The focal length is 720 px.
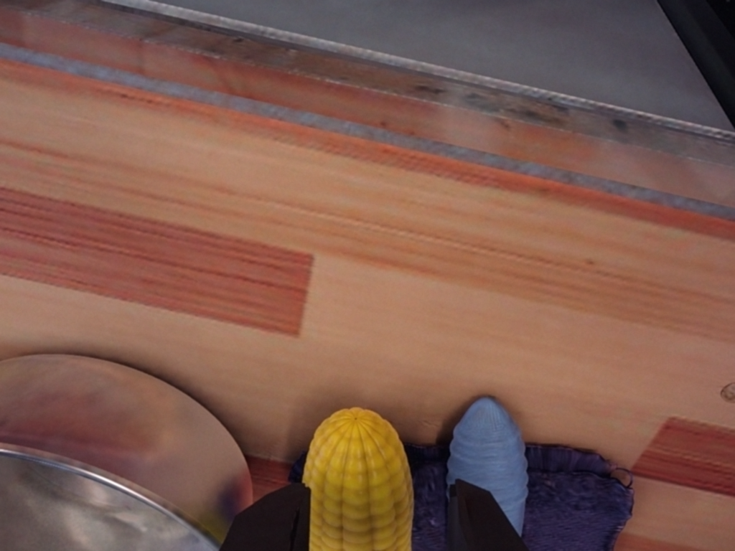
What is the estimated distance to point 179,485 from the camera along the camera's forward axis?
0.186 meters

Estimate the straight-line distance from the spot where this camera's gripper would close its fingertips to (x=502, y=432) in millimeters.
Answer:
47

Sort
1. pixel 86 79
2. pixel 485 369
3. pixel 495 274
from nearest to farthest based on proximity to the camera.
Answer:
1. pixel 86 79
2. pixel 495 274
3. pixel 485 369

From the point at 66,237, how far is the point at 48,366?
3.9 centimetres

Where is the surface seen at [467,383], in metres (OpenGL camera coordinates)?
(0.028, -0.030, -0.204)

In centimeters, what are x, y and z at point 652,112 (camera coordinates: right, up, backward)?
(7.9, 4.6, -20.2)

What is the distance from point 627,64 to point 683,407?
0.106 metres

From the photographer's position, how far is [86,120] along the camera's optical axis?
16.3 centimetres

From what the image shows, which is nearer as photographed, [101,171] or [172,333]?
[101,171]

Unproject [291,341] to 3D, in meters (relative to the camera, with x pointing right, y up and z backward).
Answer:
(-0.021, -0.018, -0.201)

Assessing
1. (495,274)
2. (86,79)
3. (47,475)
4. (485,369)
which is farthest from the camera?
(47,475)

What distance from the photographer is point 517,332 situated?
19.0 centimetres

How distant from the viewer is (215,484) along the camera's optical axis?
0.652 feet

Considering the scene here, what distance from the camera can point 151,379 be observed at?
20.7cm

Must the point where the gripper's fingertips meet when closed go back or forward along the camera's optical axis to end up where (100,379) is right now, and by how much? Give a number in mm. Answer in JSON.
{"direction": "forward", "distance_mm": 19}

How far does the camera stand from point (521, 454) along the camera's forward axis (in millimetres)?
204

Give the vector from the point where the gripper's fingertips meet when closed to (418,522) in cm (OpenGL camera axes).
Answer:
(1.6, -1.8, -4.8)

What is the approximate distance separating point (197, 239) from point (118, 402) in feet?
0.165

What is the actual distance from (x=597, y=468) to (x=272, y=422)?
9.9 cm

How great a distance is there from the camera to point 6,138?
168mm

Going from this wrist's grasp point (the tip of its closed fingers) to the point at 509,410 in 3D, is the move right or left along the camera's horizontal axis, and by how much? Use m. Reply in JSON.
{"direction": "right", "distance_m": 0.041}

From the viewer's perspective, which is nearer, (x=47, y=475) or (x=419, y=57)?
(x=419, y=57)

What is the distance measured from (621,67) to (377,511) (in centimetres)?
15.0

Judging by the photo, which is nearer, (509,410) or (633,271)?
(633,271)

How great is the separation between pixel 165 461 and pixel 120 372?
31 mm

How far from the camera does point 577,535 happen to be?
233 mm

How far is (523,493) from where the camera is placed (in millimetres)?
211
